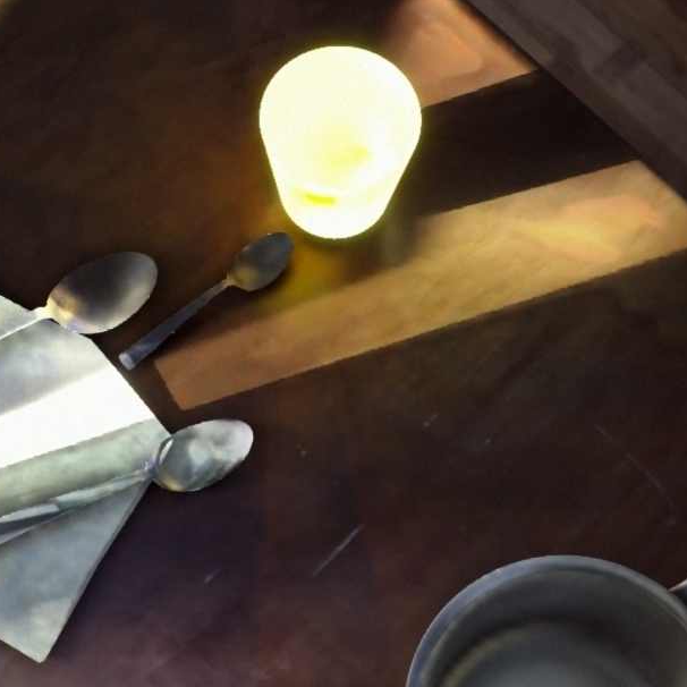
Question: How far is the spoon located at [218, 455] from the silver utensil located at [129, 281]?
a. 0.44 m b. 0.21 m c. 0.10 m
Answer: c

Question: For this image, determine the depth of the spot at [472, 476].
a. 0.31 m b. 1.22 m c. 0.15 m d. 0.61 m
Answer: b

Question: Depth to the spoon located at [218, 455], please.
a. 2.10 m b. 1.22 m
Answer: b

